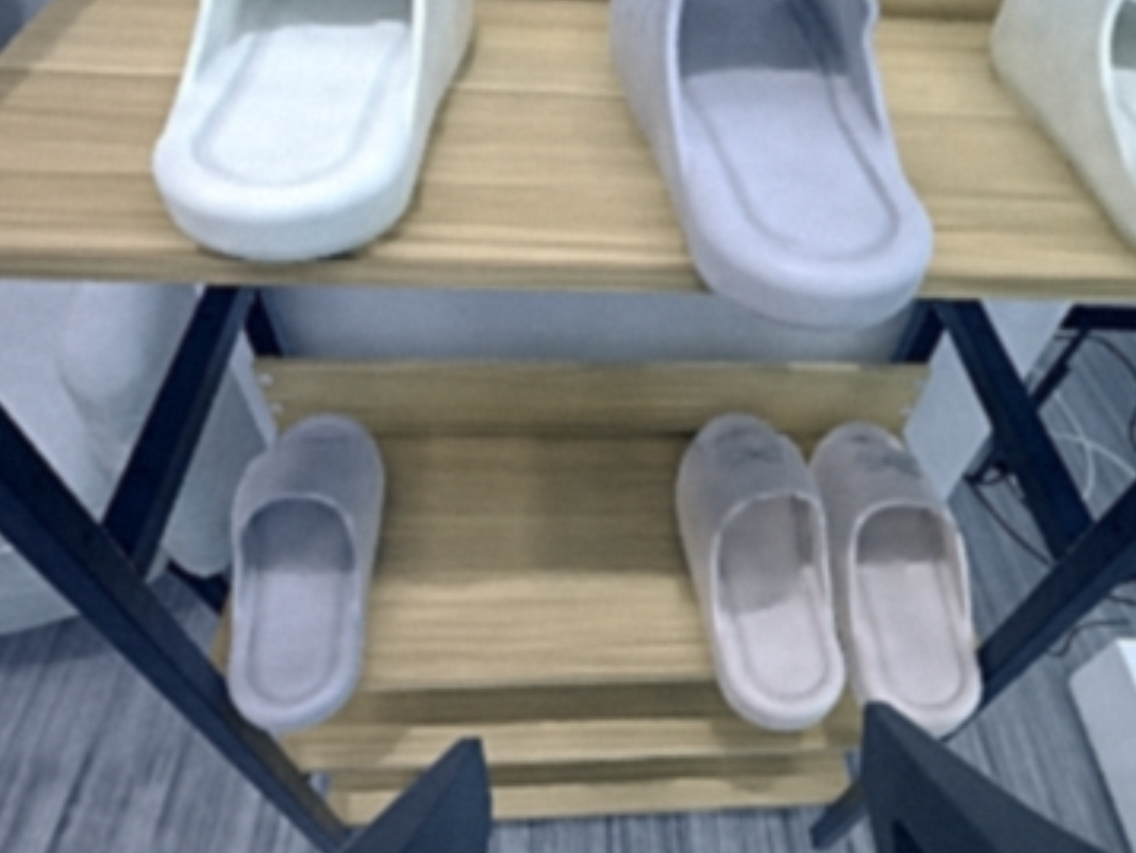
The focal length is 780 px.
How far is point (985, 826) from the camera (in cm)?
7.1
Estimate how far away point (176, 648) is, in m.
0.472
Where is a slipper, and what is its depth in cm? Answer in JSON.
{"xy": [756, 597], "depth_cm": 60.2}
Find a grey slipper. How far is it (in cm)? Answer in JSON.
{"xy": [759, 118], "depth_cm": 32.5}
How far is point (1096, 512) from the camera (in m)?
1.347
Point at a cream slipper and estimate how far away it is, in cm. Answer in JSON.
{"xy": [296, 36], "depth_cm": 33.4}
